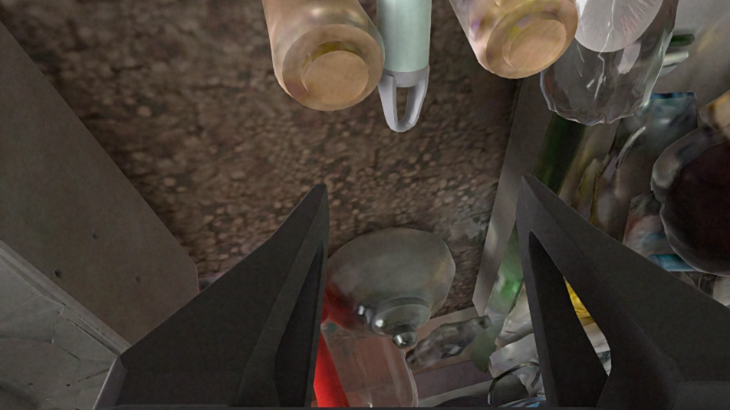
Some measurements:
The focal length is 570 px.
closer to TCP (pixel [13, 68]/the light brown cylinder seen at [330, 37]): The light brown cylinder seen at [330, 37]
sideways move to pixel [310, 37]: Left by 4.3 cm
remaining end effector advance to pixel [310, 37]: 10.5 cm
